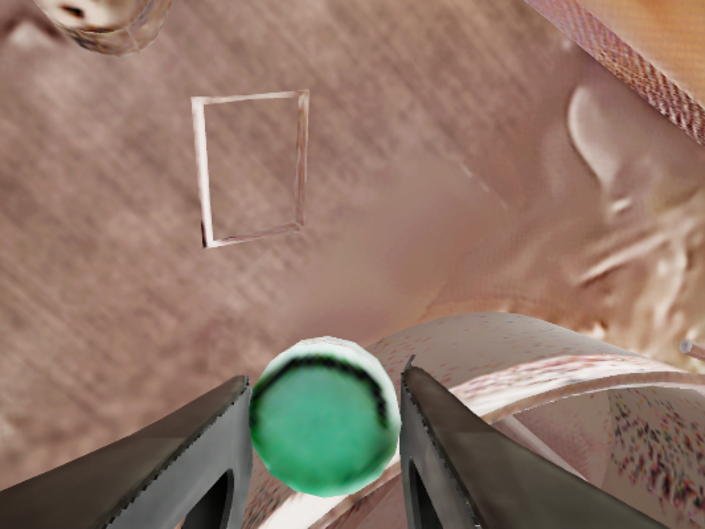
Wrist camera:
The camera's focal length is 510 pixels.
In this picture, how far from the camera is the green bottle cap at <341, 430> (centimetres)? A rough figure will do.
9 centimetres from the camera.

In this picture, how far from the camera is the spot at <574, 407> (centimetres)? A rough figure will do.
20 centimetres from the camera.

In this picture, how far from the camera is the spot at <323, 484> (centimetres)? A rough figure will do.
9 centimetres from the camera.

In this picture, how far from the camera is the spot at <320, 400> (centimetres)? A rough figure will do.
9 centimetres from the camera.

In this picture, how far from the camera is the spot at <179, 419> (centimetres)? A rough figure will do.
7 centimetres from the camera.

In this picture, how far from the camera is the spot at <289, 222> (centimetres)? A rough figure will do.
17 centimetres from the camera.

